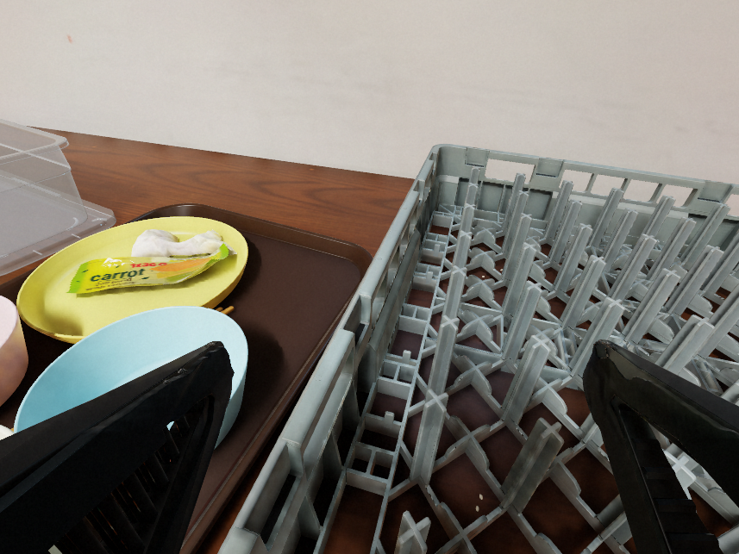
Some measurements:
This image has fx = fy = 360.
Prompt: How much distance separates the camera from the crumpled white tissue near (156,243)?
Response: 39 centimetres

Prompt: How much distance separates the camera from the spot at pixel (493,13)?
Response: 43 centimetres

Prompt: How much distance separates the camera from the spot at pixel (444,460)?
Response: 23 centimetres

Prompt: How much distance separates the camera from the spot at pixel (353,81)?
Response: 53 centimetres

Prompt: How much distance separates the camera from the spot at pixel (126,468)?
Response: 7 centimetres

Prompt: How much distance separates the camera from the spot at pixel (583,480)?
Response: 24 centimetres

